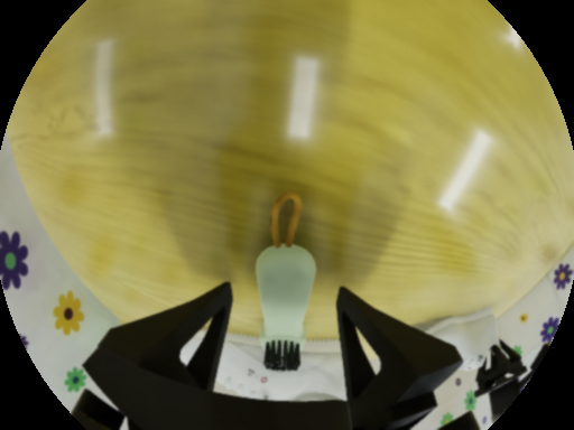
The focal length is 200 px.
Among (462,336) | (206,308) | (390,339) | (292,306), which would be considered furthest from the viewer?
(462,336)

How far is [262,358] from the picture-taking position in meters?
0.179

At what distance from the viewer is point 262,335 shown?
144 mm

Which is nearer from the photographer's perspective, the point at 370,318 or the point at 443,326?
the point at 370,318

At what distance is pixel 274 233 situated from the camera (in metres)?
0.083

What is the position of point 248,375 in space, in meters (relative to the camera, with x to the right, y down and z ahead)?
(-0.042, 0.175, 0.169)

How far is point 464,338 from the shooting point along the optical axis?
0.527 feet

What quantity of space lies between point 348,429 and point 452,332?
26.5 centimetres

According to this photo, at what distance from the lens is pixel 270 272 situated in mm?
84

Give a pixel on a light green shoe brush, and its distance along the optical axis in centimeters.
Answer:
(280, 265), 8.1 centimeters

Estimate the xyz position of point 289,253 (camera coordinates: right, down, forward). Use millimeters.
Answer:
(1, 16, 83)

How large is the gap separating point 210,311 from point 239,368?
0.159m

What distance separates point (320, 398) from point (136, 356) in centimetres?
25.8

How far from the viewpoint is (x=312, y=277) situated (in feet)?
0.289

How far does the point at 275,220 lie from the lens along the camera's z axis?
0.263ft

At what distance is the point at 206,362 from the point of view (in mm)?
75

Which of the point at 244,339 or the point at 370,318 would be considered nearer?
the point at 370,318

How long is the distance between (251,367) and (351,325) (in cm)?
15.3
